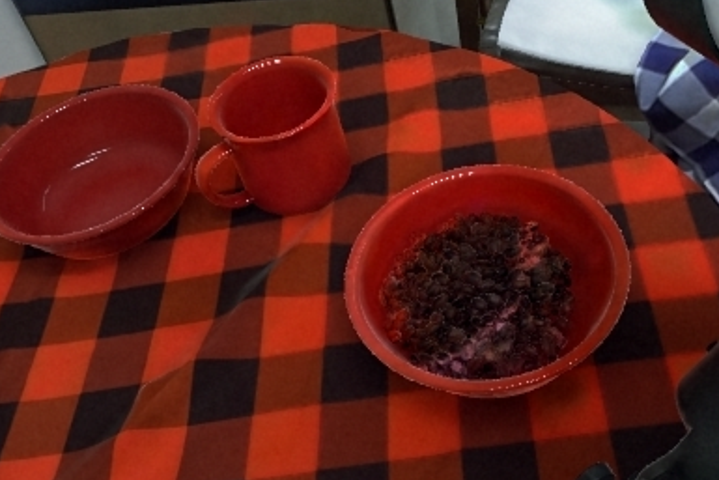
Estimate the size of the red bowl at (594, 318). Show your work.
Real size ≈ 16.0 cm
Edge pixels: (345, 281), (628, 281)
Size in the image = 628 - 345 = 283 px
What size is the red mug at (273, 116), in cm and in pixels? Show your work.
Real size ≈ 11.2 cm
Edge pixels: (273, 58), (273, 212)
Size in the image = 212 - 58 = 154 px
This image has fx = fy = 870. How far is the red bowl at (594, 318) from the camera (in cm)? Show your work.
Distance from the camera = focal length × real size / size in the image = 870 × 16.0 / 283 = 49.2 cm
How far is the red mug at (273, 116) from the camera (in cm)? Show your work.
Distance from the camera = focal length × real size / size in the image = 870 × 11.2 / 154 = 63.3 cm
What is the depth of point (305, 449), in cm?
49.1
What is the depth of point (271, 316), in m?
0.559
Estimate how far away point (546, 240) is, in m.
0.546
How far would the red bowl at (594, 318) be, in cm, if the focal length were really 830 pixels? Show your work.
Distance from the camera = focal length × real size / size in the image = 830 × 16.0 / 283 = 46.9 cm
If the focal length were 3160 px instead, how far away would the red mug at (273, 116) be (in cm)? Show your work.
Distance from the camera = focal length × real size / size in the image = 3160 × 11.2 / 154 = 229.8 cm
